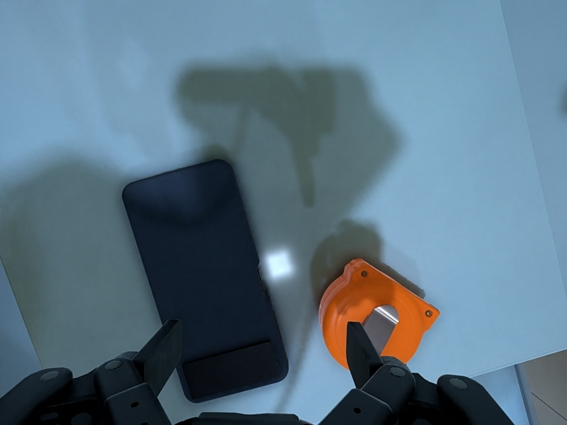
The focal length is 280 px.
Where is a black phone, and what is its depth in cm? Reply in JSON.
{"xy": [218, 354], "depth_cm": 19.8}
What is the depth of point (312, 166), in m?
0.20
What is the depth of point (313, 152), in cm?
20.1
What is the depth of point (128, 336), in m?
0.21
